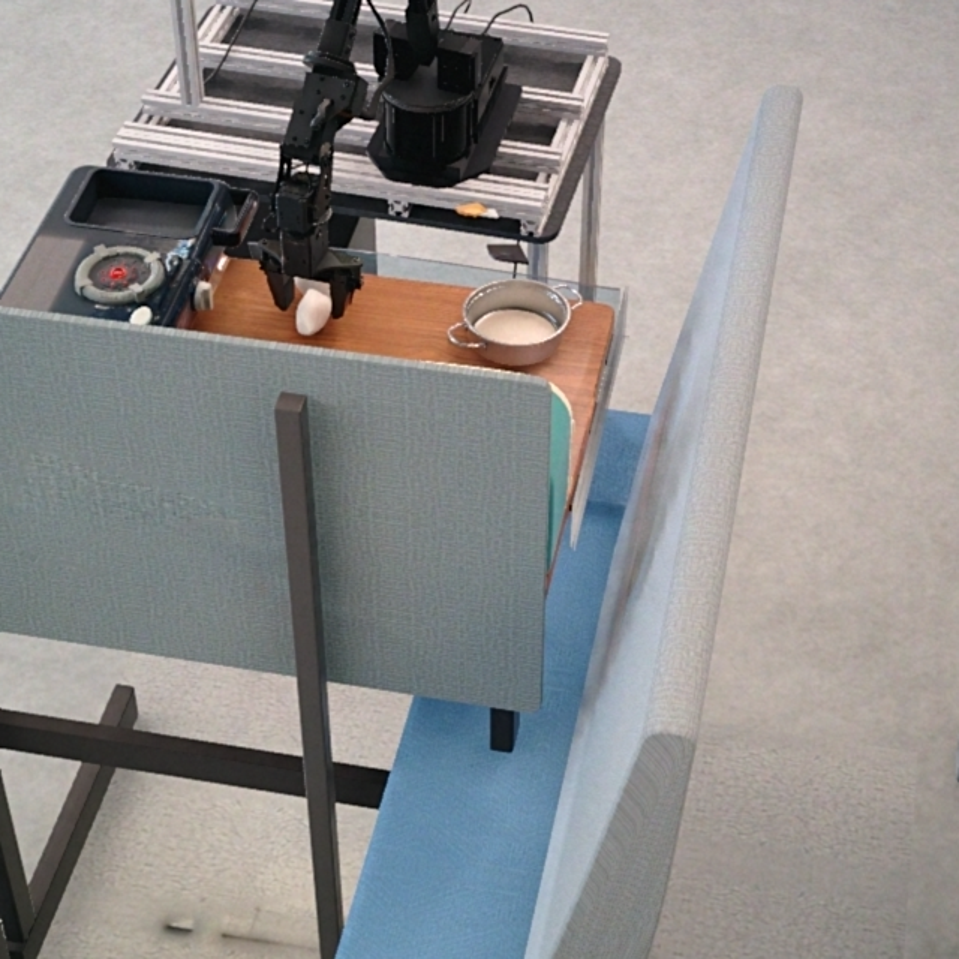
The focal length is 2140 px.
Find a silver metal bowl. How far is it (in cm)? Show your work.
Pixel: (517, 324)
Opposite edges: (472, 293), (561, 340)
Span in the image = √((561 - 472)² + (340 - 293)²) = 101 px
True span ≈ 9.8 cm
Depth = focal length · true span / span in the image = 2140 · 9.8 / 101 = 207.6 cm
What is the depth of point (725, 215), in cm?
197.7
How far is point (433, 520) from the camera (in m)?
1.696
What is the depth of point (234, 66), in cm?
237.3
